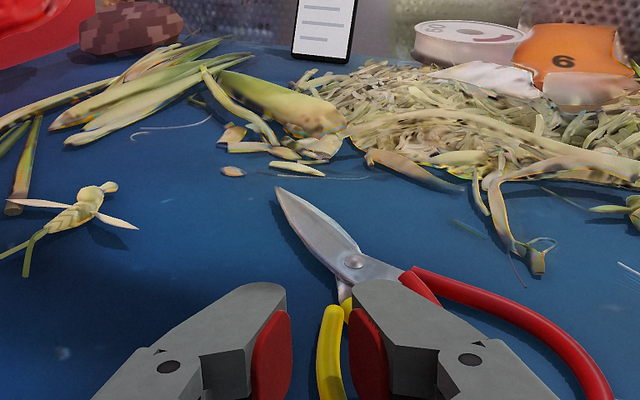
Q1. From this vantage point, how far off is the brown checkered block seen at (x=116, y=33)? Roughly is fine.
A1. 23 in

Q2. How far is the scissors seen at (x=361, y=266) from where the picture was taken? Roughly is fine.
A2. 10 in

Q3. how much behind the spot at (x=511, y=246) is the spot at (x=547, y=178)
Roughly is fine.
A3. 3 in

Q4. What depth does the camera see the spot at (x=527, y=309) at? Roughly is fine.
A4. 9 in

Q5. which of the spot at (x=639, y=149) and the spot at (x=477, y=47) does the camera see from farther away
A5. the spot at (x=477, y=47)

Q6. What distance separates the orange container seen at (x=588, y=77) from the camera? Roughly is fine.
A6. 15 in

